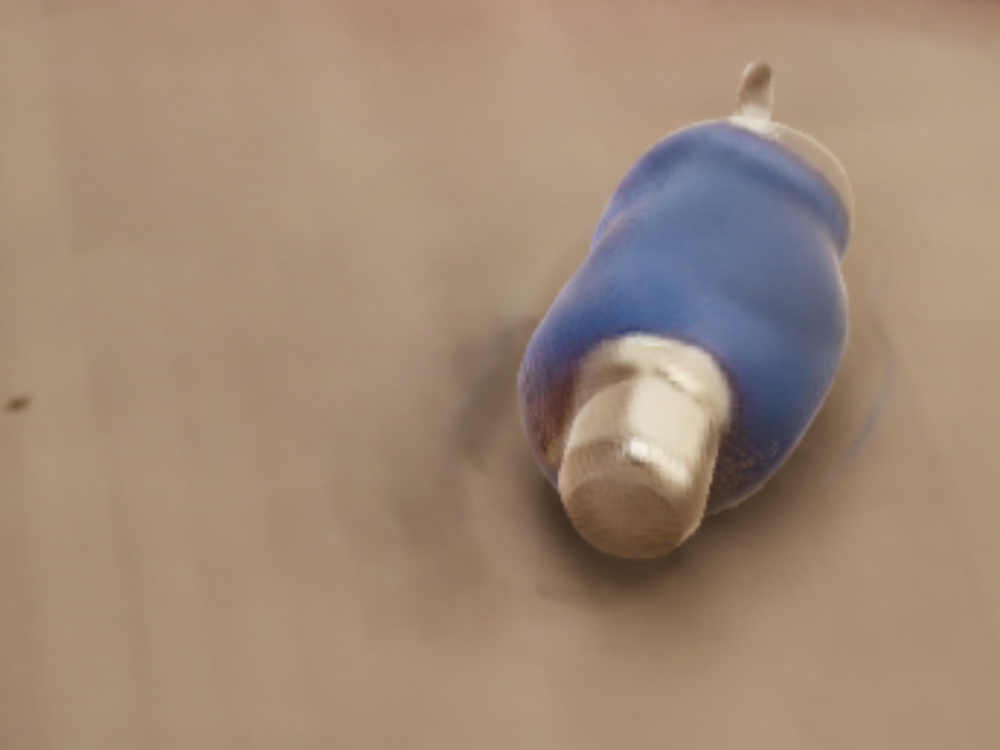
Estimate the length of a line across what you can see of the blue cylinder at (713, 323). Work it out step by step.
Actual span: about 2.8 cm
Endpoints: (590, 254), (829, 389)
Apparent span = sqrt((829 - 590)^2 + (389 - 254)^2) = 274 px
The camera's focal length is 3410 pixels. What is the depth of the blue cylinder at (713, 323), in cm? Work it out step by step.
Distance from the camera = focal length * actual span / apparent span = 3410 * 2.8 / 274 = 34.8 cm
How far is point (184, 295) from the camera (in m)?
0.365
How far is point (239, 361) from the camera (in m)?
0.354
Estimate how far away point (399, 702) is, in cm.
30.6
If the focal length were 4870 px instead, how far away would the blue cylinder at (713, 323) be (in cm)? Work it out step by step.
Distance from the camera = focal length * actual span / apparent span = 4870 * 2.8 / 274 = 49.8 cm
